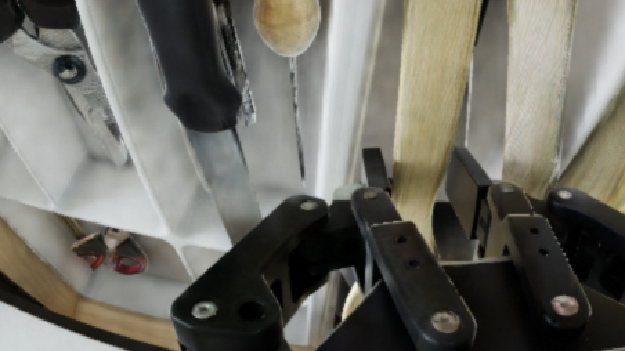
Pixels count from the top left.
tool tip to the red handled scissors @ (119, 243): 32 cm
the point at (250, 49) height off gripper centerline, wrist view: up by 4 cm
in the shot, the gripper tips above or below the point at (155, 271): above
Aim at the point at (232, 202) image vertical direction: down
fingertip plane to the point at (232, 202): 3 cm
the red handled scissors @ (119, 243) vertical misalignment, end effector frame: down by 15 cm
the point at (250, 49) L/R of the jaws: left
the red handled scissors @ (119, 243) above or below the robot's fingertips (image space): below
